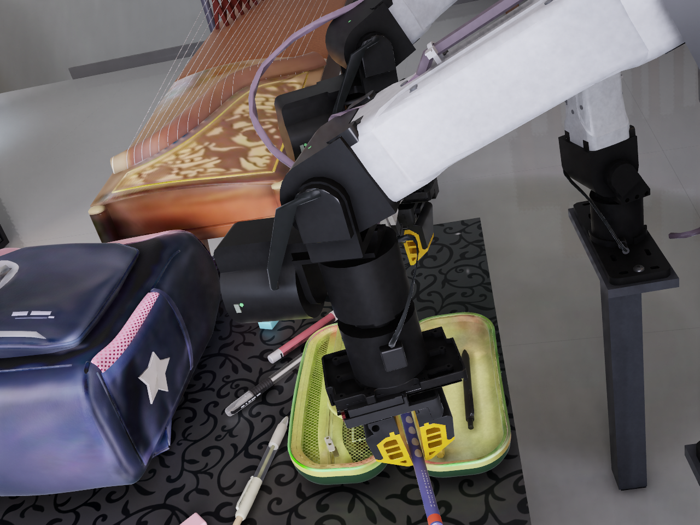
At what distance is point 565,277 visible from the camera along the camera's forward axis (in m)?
1.676

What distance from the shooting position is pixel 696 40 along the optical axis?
0.353 m

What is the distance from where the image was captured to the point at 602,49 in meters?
0.384

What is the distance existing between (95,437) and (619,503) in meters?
0.807

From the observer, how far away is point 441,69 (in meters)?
0.423

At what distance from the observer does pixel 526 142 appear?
233.5 centimetres

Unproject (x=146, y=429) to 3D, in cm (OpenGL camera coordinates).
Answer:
(-20.6, -16.9, -76.6)

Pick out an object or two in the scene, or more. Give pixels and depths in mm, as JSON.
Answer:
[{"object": "clear pen", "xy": [271, 381], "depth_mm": 863}, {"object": "white pen", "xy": [273, 448], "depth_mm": 766}, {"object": "black pen", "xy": [466, 363], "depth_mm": 809}, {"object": "blue dotted pencil", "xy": [433, 512], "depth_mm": 548}]

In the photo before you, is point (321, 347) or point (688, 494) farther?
point (688, 494)

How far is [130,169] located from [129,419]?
19.53 inches

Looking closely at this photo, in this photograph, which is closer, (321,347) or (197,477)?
(197,477)

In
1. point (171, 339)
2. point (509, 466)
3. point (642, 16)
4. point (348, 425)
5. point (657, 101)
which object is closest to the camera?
point (642, 16)

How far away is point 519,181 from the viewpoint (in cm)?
212.2

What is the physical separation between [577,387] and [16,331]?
0.988m

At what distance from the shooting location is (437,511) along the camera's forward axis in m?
0.549

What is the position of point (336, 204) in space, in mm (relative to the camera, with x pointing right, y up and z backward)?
(-8, 34, -446)

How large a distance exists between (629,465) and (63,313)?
2.742 ft

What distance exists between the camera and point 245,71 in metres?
1.288
